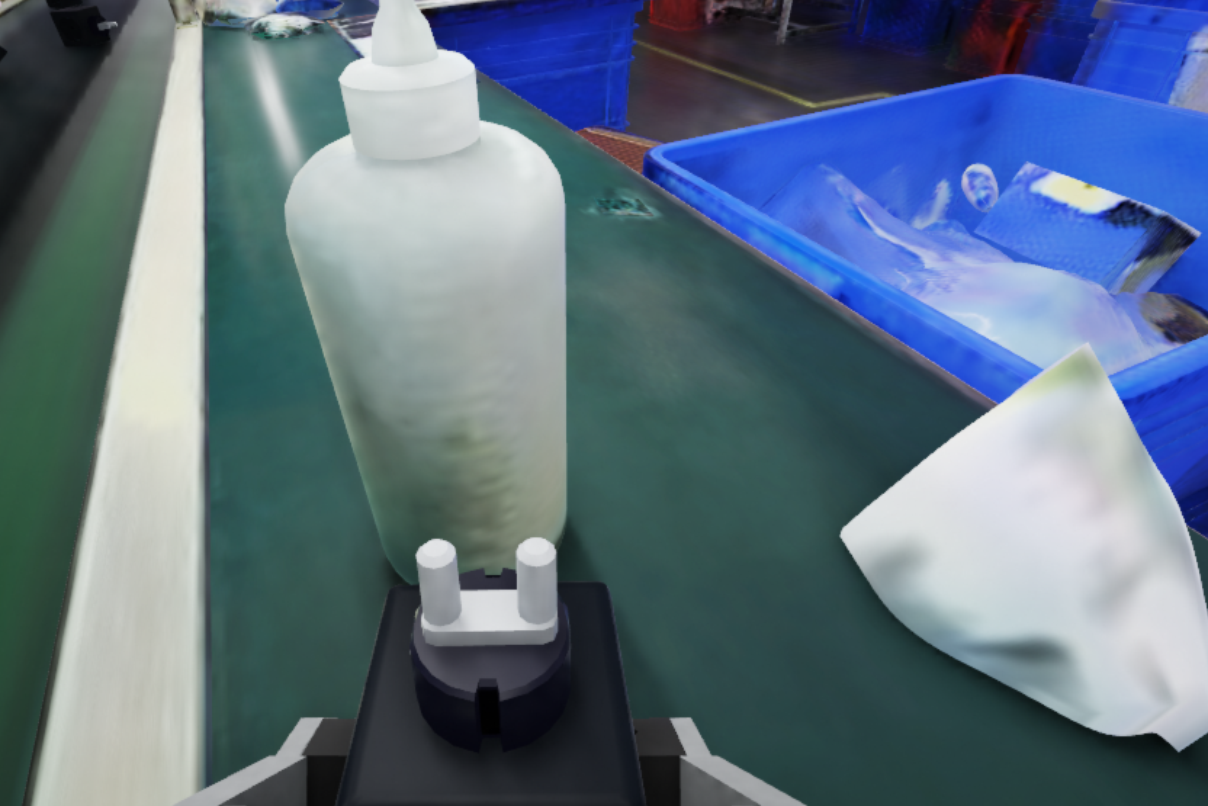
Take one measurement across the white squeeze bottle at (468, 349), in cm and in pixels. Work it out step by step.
Physical size ≈ 6.8 cm
Opposite edges: (326, 364), (565, 340)
Size in the image = √((565 − 326)² + (364 − 340)²) = 240 px
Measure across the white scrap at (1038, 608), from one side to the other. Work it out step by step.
Physical size ≈ 7.4 cm
Opposite edges: (961, 660), (1181, 514)
Size in the image = √((1181 − 961)² + (660 − 514)²) = 264 px
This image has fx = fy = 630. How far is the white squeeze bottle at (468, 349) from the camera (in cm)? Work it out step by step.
Depth = focal length × physical size / size in the image = 630 × 6.8 / 240 = 17.9 cm
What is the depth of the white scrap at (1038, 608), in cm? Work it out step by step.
Depth = focal length × physical size / size in the image = 630 × 7.4 / 264 = 17.7 cm
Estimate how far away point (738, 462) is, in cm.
28.0
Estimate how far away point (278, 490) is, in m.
0.281
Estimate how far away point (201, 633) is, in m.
0.220
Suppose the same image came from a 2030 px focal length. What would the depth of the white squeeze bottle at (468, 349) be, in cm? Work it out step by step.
Depth = focal length × physical size / size in the image = 2030 × 6.8 / 240 = 57.5 cm
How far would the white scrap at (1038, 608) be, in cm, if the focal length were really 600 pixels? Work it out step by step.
Depth = focal length × physical size / size in the image = 600 × 7.4 / 264 = 16.8 cm
